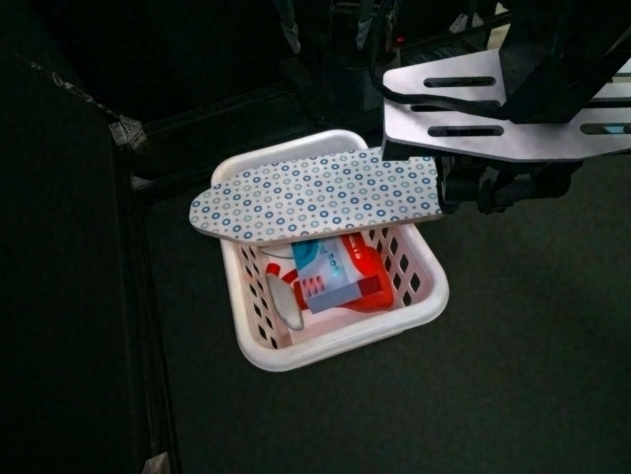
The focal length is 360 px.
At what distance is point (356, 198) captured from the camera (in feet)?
1.252

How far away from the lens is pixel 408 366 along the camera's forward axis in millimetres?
394

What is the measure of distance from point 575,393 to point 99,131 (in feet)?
2.433

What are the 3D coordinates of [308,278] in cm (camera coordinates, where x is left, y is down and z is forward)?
(0.8, 4.4, 38.1)

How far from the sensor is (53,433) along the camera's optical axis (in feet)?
0.809

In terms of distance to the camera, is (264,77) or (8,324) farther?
(264,77)

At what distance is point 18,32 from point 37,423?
0.457 metres

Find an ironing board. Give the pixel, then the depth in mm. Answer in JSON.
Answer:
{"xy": [273, 214], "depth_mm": 380}

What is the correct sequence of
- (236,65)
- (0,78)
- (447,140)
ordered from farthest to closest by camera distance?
(236,65), (0,78), (447,140)

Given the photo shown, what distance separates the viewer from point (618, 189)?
1.666 feet

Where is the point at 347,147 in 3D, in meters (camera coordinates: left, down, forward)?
(-0.042, -0.117, 0.467)

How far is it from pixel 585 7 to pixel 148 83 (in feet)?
2.259

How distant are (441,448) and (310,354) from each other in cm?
17.1

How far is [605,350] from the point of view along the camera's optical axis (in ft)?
1.261

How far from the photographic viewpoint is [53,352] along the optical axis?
27.9 centimetres

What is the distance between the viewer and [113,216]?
0.511 metres

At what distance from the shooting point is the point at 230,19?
632 millimetres

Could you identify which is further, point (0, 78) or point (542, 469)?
point (0, 78)
